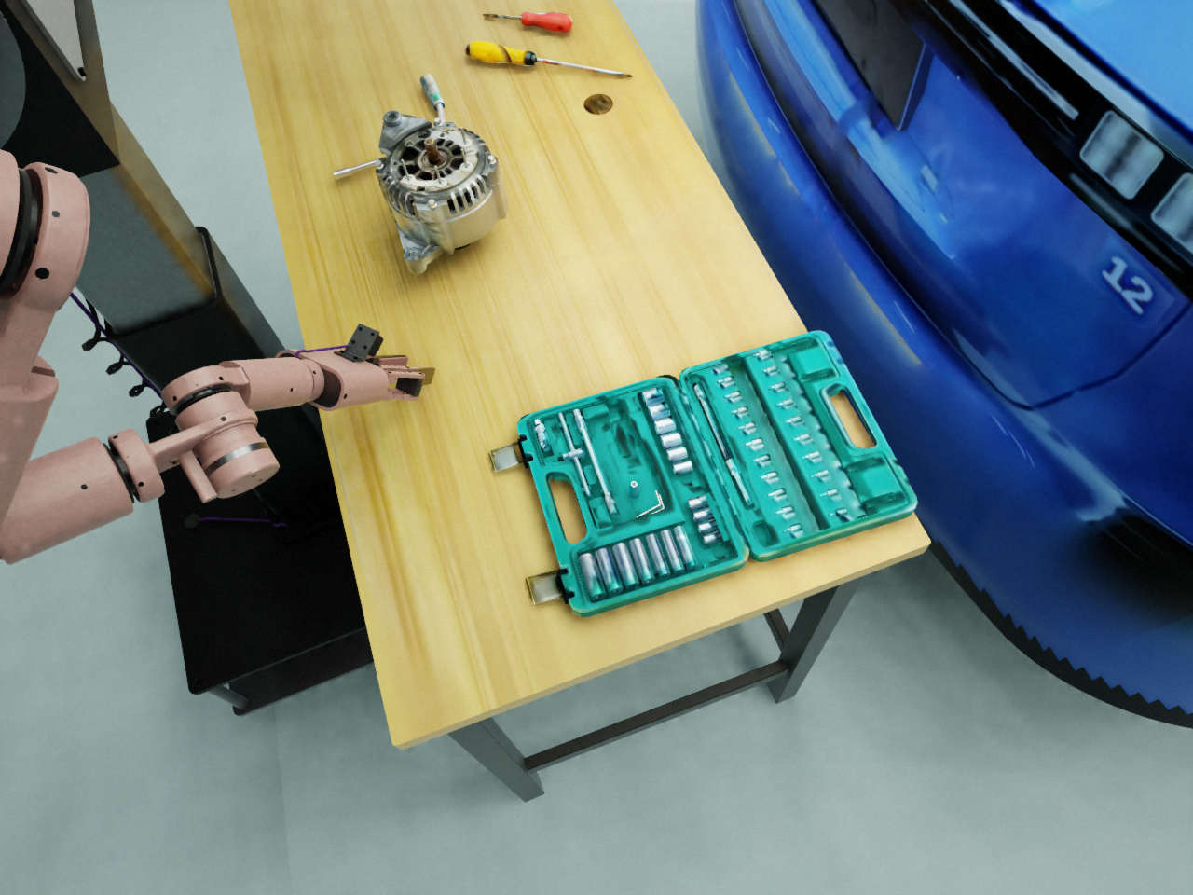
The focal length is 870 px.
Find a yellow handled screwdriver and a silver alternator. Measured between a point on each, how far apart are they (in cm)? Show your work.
Yellow handled screwdriver: at (527, 60), depth: about 132.7 cm
Silver alternator: at (442, 163), depth: about 107.3 cm
Difference across the image: about 25.6 cm
Depth difference = 132.7 - 107.3 = 25.4 cm
Straight-line distance = sqrt(difference across the image^2 + depth difference^2) = sqrt(25.6^2 + 25.4^2) = 36.1 cm
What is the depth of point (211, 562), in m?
1.507
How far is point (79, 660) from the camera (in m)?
1.773
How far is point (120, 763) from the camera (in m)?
1.668
